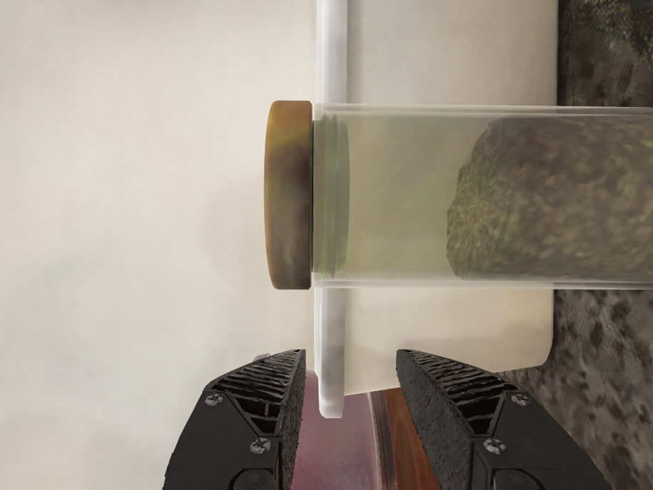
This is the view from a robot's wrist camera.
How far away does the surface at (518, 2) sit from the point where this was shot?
17.5 cm
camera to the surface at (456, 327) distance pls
17.3 cm
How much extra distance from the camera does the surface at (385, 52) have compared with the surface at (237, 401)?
6.1 cm
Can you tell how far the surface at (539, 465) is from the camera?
8.0 cm
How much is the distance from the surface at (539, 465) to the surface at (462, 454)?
1.7 cm
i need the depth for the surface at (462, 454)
9.2 cm
